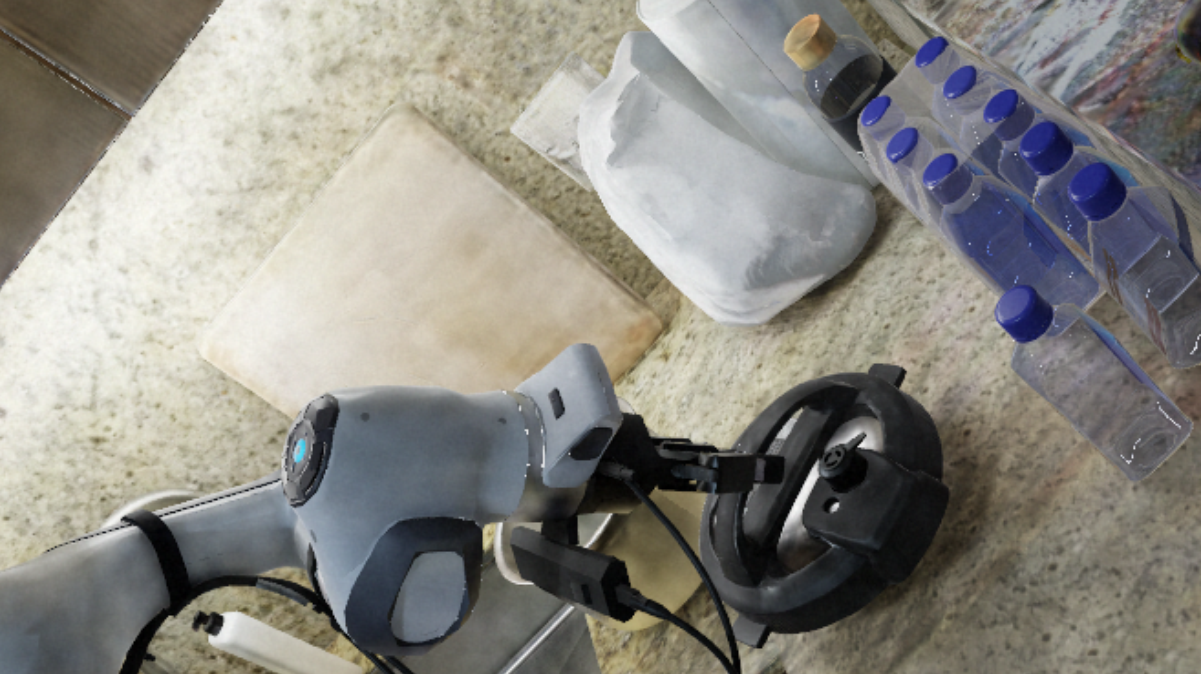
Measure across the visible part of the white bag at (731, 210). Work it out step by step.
Physical size ≈ 29.2 cm
Endpoints: (582, 102), (826, 280)
Apparent size = sqrt((826 - 582)^2 + (280 - 102)^2) = 302 px
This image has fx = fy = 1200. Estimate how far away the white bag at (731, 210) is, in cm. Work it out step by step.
Depth = focal length * physical size / apparent size = 1200 * 29.2 / 302 = 116.0 cm
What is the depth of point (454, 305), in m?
1.346
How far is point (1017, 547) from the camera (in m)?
0.901
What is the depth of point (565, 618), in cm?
154.2
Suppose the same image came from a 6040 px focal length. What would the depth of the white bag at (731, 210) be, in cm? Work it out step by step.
Depth = focal length * physical size / apparent size = 6040 * 29.2 / 302 = 584.0 cm
